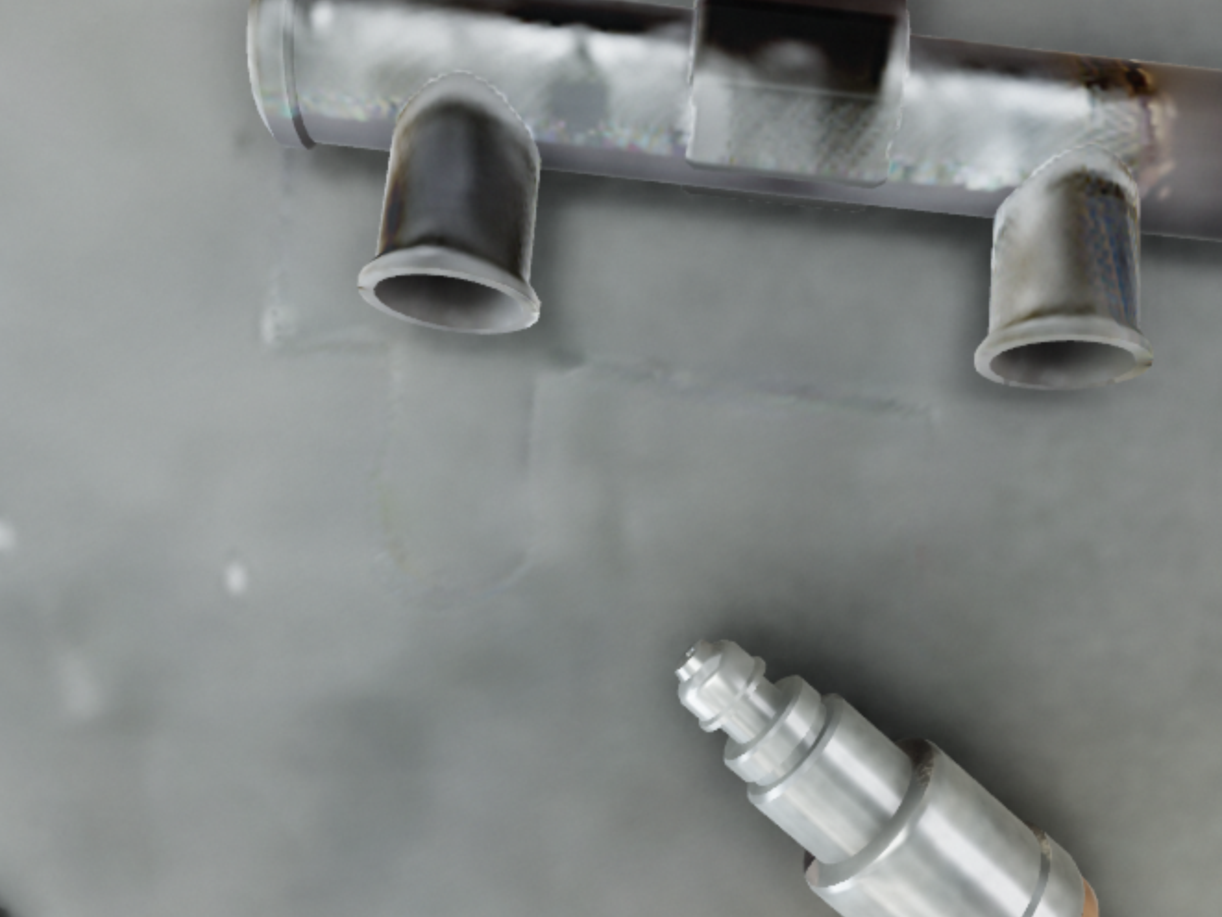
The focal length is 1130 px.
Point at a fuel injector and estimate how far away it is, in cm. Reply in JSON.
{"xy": [989, 882], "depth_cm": 12.7}
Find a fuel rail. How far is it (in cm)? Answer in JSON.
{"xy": [1060, 145], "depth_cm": 11.6}
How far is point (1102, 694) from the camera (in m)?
0.15
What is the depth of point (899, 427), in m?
0.14
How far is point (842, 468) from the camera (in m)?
0.14
